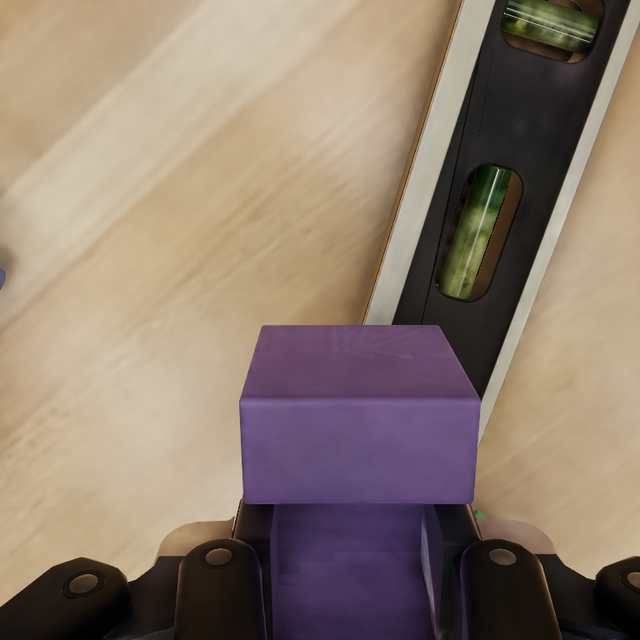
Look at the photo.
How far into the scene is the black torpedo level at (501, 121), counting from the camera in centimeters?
16.3
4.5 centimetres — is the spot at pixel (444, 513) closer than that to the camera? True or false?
false
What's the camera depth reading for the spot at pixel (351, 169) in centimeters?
18.1
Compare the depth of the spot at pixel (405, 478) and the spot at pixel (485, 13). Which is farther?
spot at pixel (485, 13)
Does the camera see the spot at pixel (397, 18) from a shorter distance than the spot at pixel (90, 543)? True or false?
true
